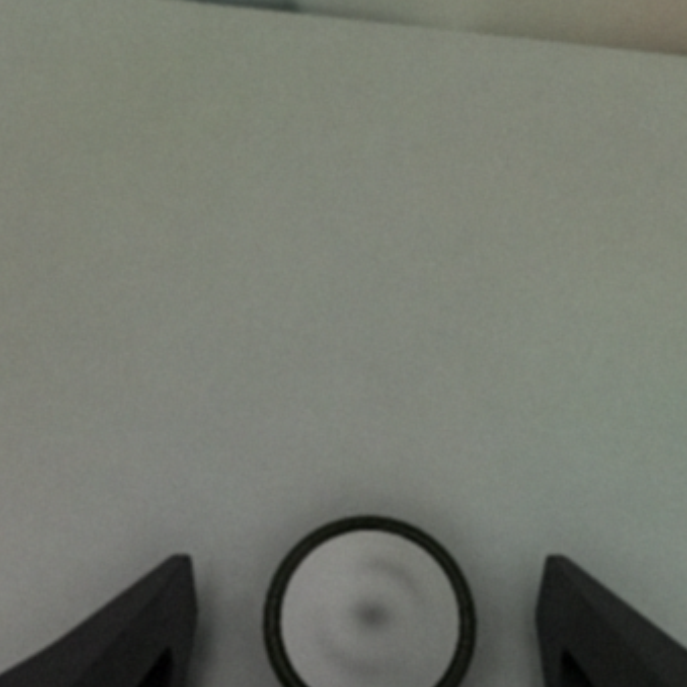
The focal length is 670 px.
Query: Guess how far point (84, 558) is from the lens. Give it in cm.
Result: approx. 12.7 centimetres
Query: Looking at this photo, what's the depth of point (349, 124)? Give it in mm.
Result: approx. 198 millimetres
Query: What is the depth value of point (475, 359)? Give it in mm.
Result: approx. 151 millimetres
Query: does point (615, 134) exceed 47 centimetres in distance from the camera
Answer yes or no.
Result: no
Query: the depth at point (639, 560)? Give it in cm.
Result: approx. 12.4 centimetres
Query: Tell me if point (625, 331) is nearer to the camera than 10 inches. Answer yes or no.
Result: yes
